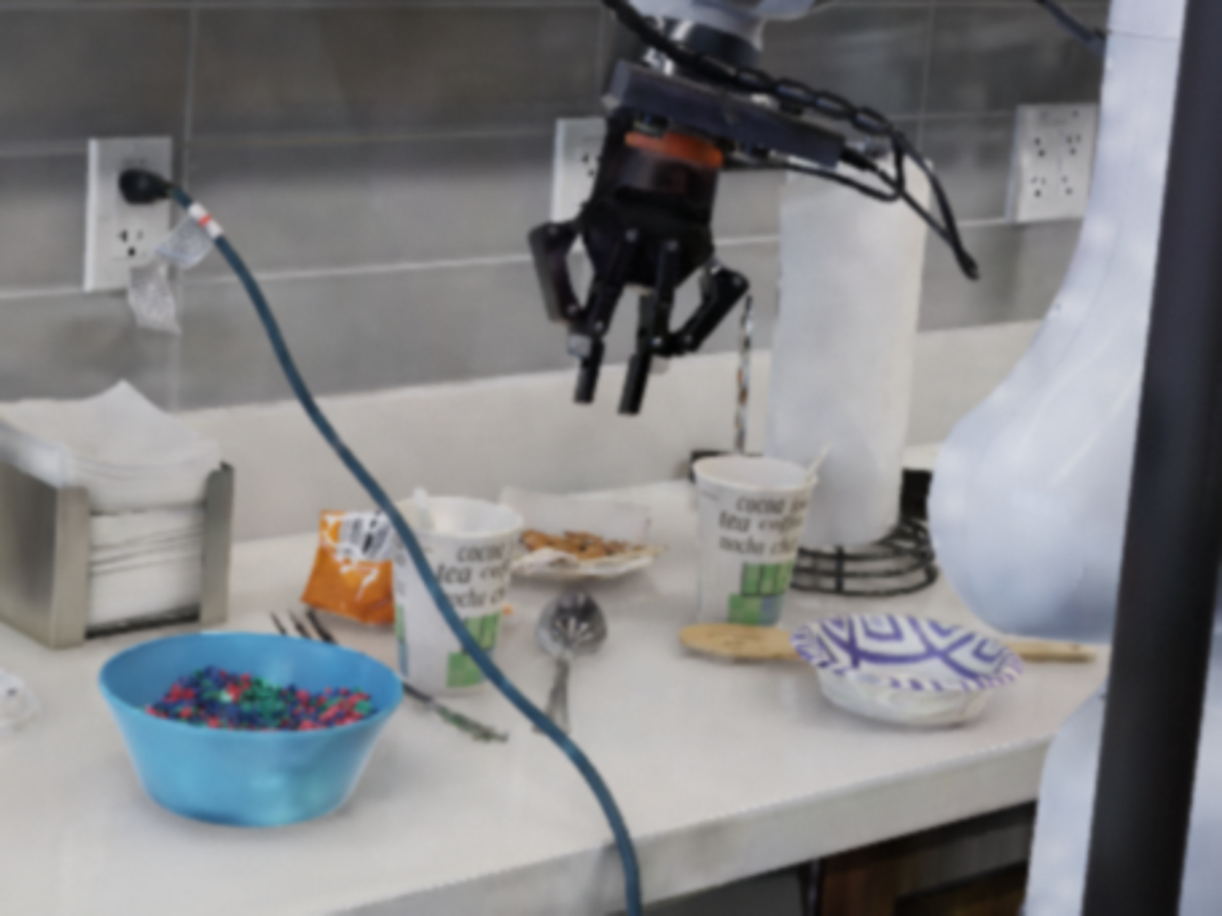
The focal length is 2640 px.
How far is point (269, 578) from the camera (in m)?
1.936
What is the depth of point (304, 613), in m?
1.859
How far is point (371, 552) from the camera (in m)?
1.828
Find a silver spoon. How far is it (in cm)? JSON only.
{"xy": [578, 603], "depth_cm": 184.3}
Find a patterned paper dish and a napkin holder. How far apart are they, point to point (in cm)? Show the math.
Patterned paper dish: at (927, 664), depth ≈ 179.4 cm
Napkin holder: at (22, 565), depth ≈ 177.2 cm
Difference across the image ≈ 61.7 cm
Depth difference = 179.4 - 177.2 = 2.2 cm
Total distance = sqrt(difference across the image^2 + depth difference^2) = sqrt(61.7^2 + 2.2^2) = 61.7 cm
